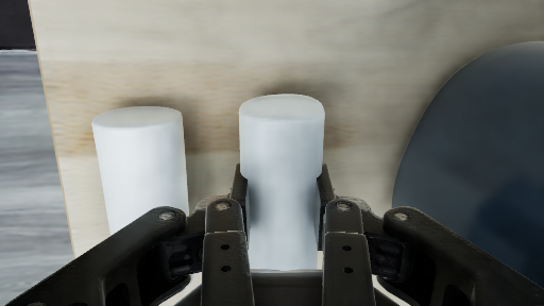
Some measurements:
measured depth of the point at column 343, row 210 ... 13.4 cm.
measured depth of the point at column 223, row 81 ... 17.9 cm.
measured depth of the point at column 113, row 91 ... 17.3 cm.
measured depth of the point at column 209, row 31 ... 17.0 cm.
